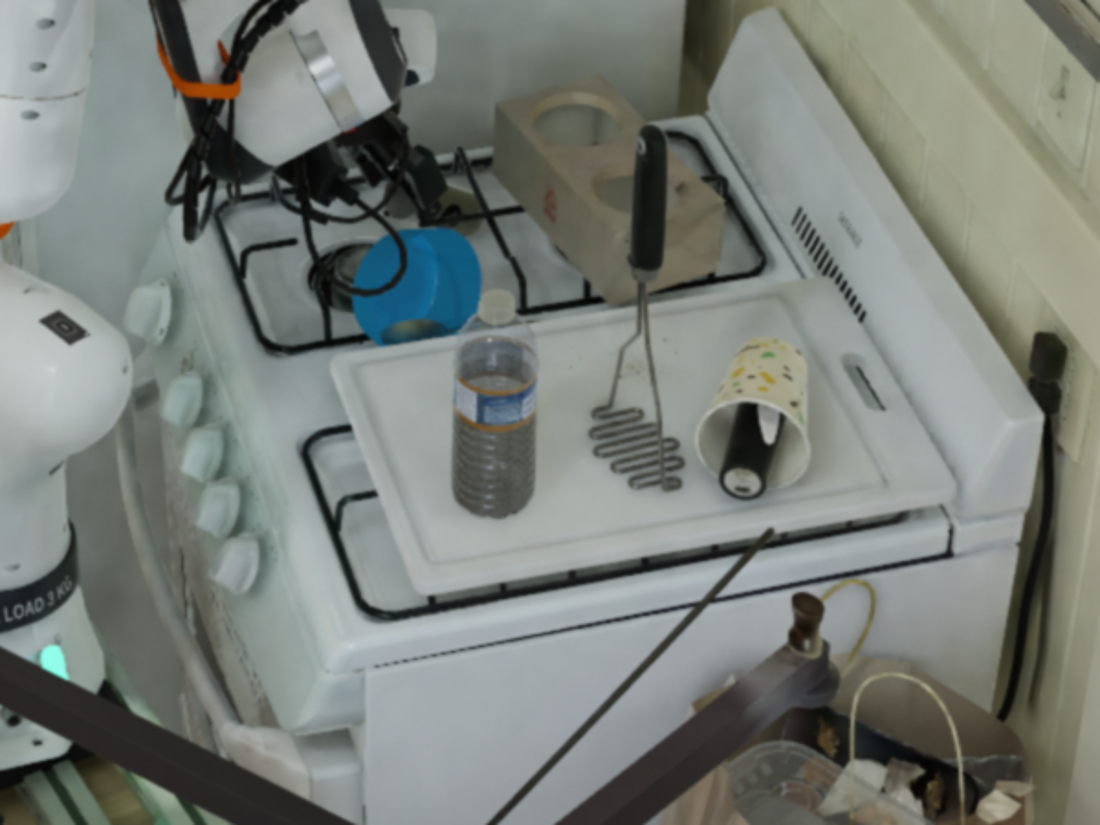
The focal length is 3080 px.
Prompt: In the real world, how wide is the water bottle at x=479, y=481? (Unit: cm) Leave out the unit.
Response: 6

